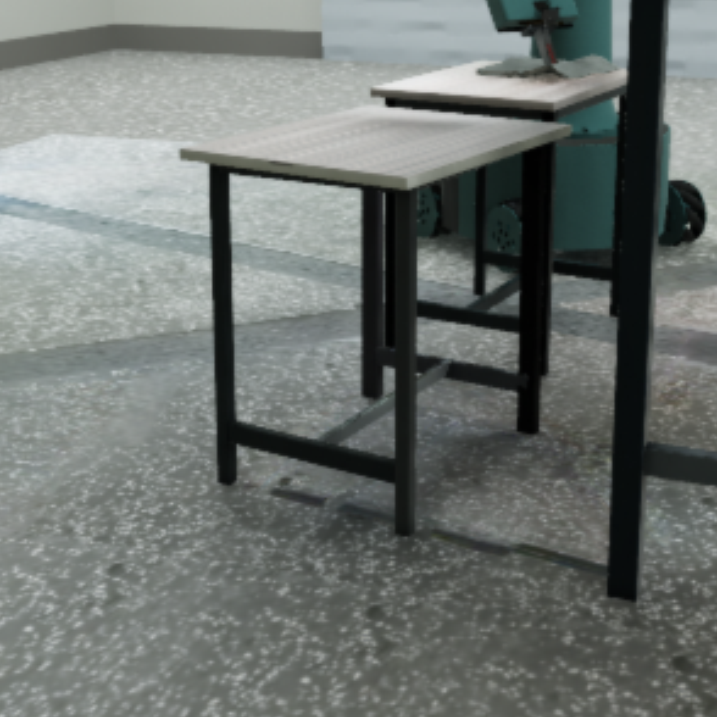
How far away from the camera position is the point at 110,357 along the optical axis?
2.15 metres

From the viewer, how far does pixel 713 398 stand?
1.95 meters

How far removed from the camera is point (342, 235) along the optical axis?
9.427 feet

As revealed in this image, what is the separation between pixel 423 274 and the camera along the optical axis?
2.58 meters

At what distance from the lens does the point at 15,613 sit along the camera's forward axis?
4.609ft

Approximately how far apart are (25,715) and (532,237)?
87.1 cm

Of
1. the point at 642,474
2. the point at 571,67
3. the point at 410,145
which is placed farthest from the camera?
the point at 571,67

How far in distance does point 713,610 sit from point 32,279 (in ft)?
5.26

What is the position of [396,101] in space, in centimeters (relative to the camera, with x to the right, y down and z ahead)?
(6.0, -40.4, 201.9)

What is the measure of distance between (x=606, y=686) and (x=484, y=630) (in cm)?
14.5

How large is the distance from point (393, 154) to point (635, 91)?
0.35 meters

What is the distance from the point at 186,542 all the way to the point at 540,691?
0.47m

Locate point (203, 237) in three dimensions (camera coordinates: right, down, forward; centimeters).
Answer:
(-33.9, -26.6, 286.3)

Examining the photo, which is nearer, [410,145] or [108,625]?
[108,625]

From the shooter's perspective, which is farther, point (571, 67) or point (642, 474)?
point (571, 67)

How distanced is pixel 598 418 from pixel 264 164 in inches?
26.64

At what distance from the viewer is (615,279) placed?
2.29m

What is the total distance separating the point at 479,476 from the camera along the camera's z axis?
1.70m

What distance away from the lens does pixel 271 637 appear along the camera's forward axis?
1354mm

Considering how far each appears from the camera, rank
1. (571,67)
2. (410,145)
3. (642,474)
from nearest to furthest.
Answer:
(642,474), (410,145), (571,67)

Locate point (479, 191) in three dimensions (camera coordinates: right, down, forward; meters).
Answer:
(0.222, -0.306, 2.371)

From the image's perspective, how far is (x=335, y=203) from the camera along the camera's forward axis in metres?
3.16
